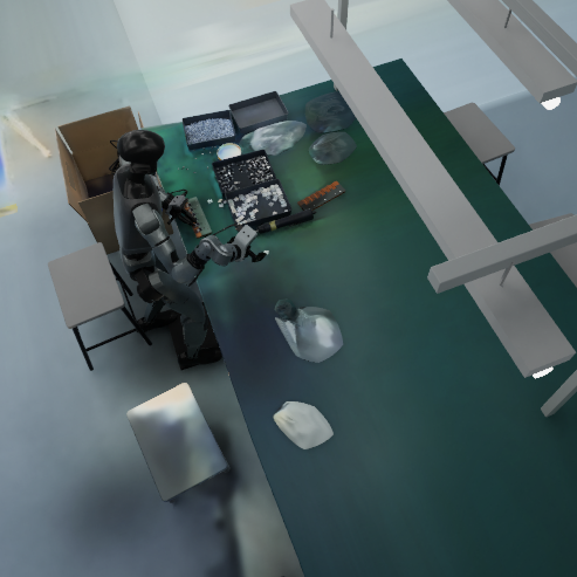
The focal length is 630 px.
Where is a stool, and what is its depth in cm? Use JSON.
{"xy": [185, 428], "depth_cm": 223.8}
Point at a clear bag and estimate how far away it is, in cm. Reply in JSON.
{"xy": [339, 145], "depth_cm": 251.6}
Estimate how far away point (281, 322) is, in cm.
211.4
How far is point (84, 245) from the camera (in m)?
3.246
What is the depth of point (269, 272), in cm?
223.6
